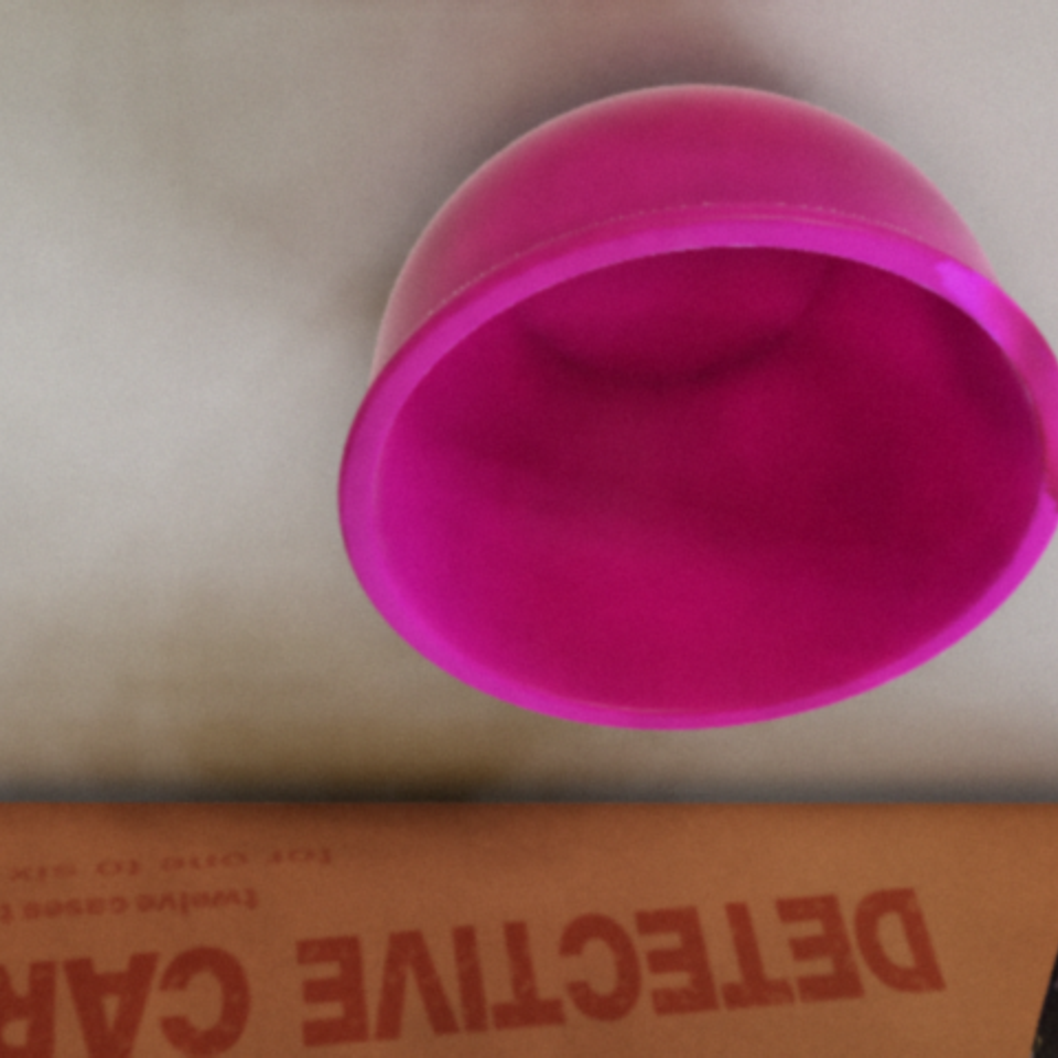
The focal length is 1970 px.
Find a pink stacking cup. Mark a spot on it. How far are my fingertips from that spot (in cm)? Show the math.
Where the fingertips would meet: pixel (443, 886), depth: about 15.2 cm
Pink stacking cup: pixel (721, 371), depth: about 19.4 cm
Forward = object depth - fingertip depth = 19.4 - 15.2 = 4.2 cm
Right of the fingertips: about 2.9 cm
Down from the fingertips: about -4.3 cm
Distance = sqrt(forward^2 + right^2 + down^2) = sqrt(4.2^2 + 2.9^2 + (-4.3)^2) = 6.7 cm
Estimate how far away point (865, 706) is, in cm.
23.5
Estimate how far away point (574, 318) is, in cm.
18.9
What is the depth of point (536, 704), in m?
0.179
